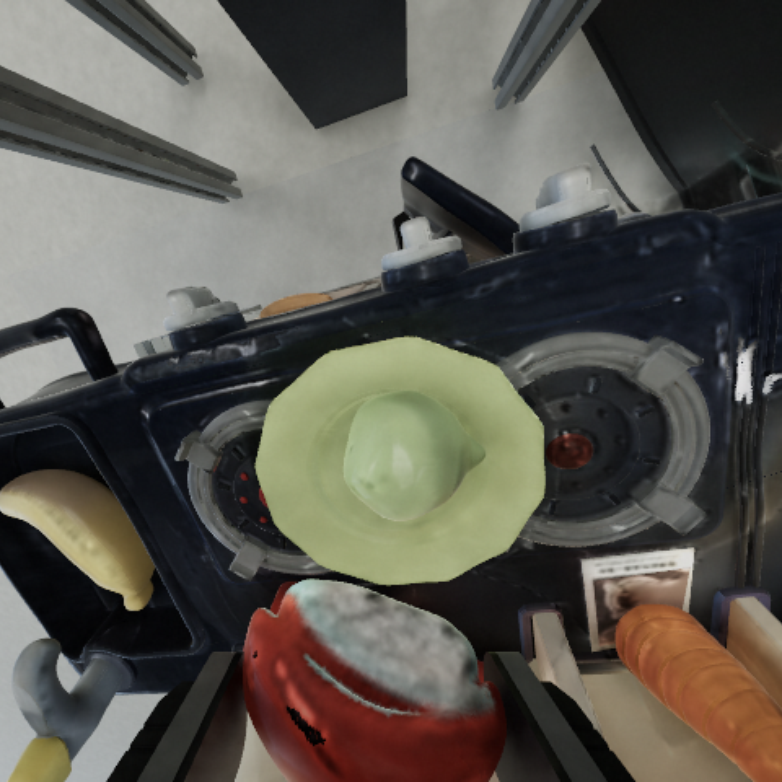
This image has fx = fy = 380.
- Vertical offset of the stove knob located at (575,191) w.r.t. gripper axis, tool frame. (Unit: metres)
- Nudge it 0.126 m up.
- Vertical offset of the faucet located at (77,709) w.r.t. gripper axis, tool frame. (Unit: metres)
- Nudge it 0.088 m down.
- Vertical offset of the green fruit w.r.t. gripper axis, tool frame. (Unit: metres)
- Nudge it 0.054 m up.
